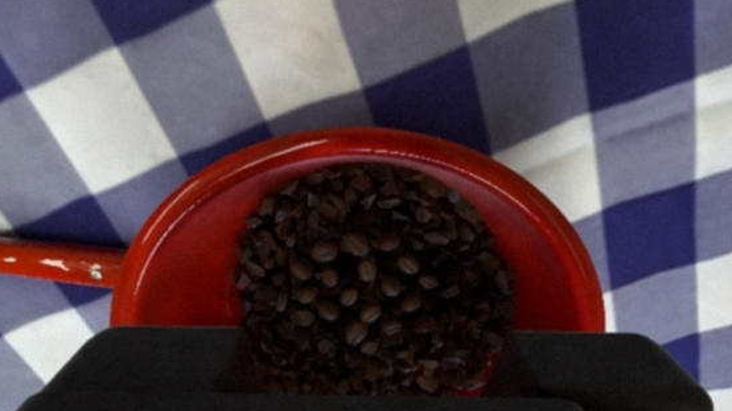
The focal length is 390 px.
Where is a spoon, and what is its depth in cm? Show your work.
Position in the image: (83, 258)
Endpoints: (29, 277), (33, 240)
Span in pixels = √((33 - 29)² + (277 - 240)²) = 37 px
True span ≈ 1.6 cm
Depth = focal length × true span / span in pixels = 390 × 1.6 / 37 = 16.9 cm
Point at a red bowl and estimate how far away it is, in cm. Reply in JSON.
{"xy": [531, 241], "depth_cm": 12.6}
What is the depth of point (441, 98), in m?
0.150
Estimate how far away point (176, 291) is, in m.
0.140
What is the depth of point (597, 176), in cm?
16.4
